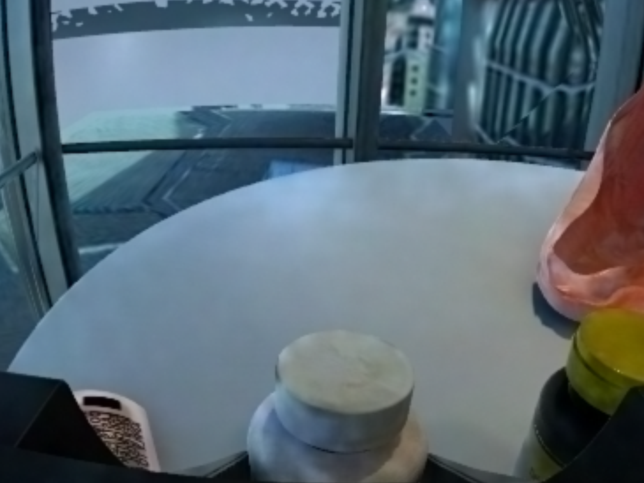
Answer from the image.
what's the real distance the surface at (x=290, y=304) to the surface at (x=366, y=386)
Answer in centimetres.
Estimated: 22.1 cm.
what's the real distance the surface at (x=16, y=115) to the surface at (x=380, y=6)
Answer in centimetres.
Estimated: 105.1 cm.
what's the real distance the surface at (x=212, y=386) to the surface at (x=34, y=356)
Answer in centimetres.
Estimated: 12.2 cm.
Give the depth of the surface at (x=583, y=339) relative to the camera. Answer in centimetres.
Roughly 12.7 cm from the viewpoint.
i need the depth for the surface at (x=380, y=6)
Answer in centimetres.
About 111.1 cm from the camera.
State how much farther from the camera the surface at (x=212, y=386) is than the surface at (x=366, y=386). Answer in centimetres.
The surface at (x=212, y=386) is farther by 13.7 cm.
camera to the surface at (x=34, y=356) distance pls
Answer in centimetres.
Its depth is about 27.4 cm.
